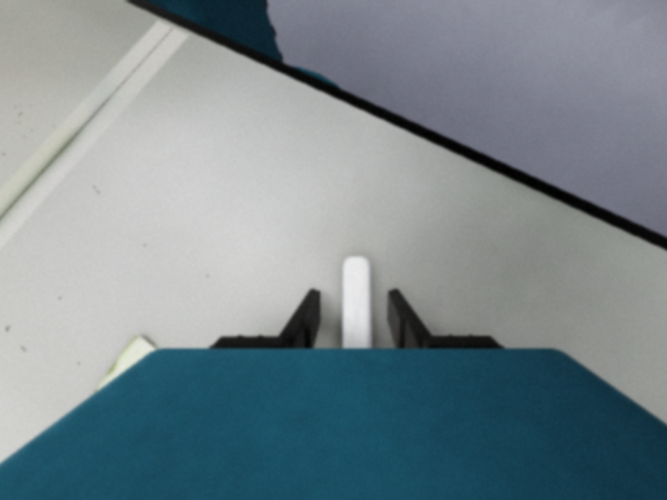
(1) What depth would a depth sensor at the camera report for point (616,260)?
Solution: Roughly 16.4 centimetres from the viewpoint.
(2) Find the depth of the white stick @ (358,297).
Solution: Looks like 17.0 centimetres.
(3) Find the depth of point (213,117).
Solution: Around 22.3 centimetres.
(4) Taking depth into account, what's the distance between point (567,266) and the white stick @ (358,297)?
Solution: Looks like 16.5 centimetres.
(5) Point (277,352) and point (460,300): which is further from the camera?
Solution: I'd go with point (460,300).
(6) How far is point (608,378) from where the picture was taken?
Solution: 14.9 centimetres.
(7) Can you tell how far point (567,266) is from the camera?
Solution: The camera is 16.7 centimetres from point (567,266).
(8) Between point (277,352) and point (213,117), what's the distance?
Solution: Straight line: 22.9 centimetres.
